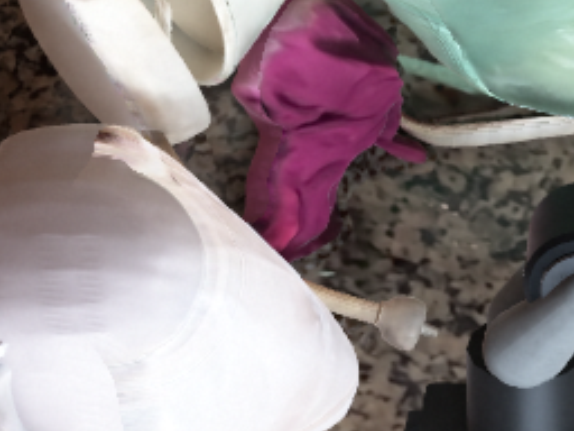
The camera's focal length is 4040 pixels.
please estimate depth for the white plastic bag at pixel <45, 340>
Round it.
Answer:
1.9 meters
How far does the camera sit from the magenta cloth at pixel <321, 88>? Round it.
Answer:
2.1 meters
How far into the scene is the thin beige rod at pixel <393, 322>, counting from the camera? Round it.
Answer:
2.1 meters
I'm wondering how far the white plastic bag at pixel <45, 340> is from the thin beige rod at pixel <393, 322>. Round it.
Answer:
0.2 meters
How far does the camera sit from the surface at <258, 360>? Round it.
Answer:
1.9 meters
From this vantage point, how far off is the surface at <14, 346>? Round it.
Answer:
1.9 meters
